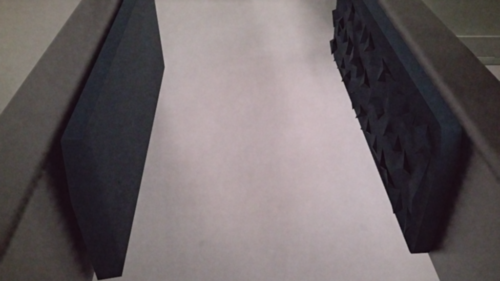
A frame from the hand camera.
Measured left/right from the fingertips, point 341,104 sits 3.6 centimetres right.
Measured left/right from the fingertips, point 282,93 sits 1.5 centimetres right.
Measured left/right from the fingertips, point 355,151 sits 4.2 centimetres right.
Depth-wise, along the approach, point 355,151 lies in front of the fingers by 5.3 centimetres.
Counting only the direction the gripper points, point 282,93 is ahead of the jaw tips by 6.0 centimetres.
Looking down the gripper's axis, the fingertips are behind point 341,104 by 5.9 centimetres.
